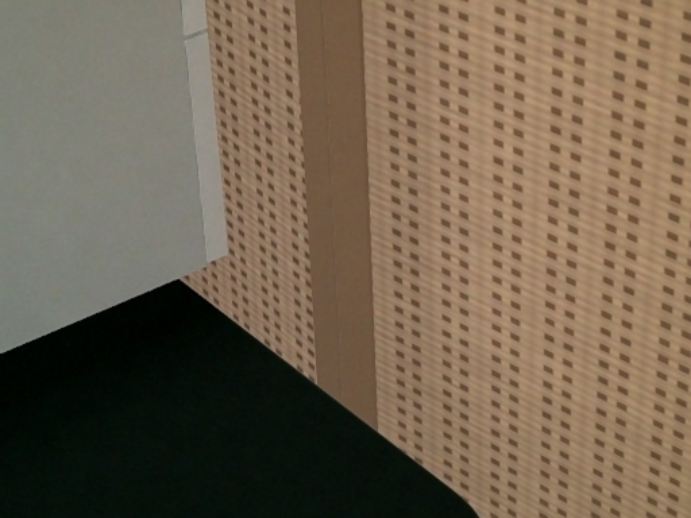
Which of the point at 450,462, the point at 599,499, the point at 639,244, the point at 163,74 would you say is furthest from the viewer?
the point at 450,462

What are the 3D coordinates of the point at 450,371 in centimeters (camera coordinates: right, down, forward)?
(7.8, 8.5, 142.6)

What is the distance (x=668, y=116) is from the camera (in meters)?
1.158

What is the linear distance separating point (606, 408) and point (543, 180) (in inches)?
6.93

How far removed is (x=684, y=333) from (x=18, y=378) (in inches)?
17.05

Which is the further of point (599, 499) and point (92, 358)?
point (599, 499)

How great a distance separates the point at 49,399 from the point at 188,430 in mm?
97

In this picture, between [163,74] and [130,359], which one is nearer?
[163,74]

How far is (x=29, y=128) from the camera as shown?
110.9 cm

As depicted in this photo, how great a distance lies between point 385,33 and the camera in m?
1.299

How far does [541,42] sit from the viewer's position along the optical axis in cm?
120.2

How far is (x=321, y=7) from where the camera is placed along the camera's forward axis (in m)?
1.327

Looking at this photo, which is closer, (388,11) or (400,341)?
(388,11)

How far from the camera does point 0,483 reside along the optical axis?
1.147m

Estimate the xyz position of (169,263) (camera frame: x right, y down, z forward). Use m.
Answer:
(-0.113, 0.003, 1.223)

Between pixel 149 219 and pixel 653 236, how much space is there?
32.1 cm

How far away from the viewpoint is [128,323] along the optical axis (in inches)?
48.97

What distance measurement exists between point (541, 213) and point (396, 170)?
131mm

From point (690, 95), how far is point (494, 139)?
6.82 inches

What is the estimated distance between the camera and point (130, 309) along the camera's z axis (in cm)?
123.9

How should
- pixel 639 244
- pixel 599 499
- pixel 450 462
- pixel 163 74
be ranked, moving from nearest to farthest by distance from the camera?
pixel 163 74, pixel 639 244, pixel 599 499, pixel 450 462

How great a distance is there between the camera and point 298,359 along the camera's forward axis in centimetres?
157.9

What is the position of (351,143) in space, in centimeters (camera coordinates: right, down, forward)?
(0.4, -8.3, 137.3)
